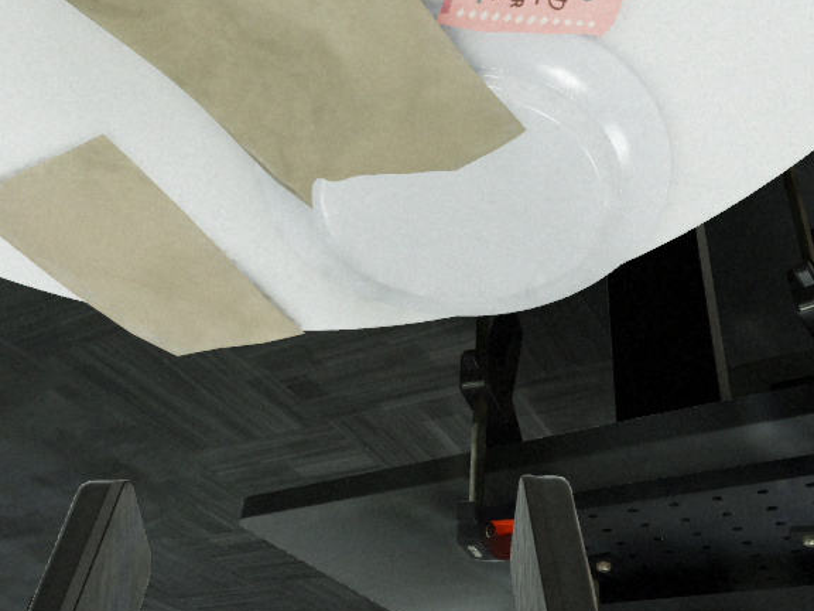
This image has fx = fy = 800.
the brown napkin at (390, 77) distance (gripper tips): 22.1 cm
fingertip-to-clear plastic disc at (601, 200) distance: 26.0 cm
depth of point (503, 495): 52.7 cm
point (503, 495) offset left or right of the fingertips: right: 8.2 cm
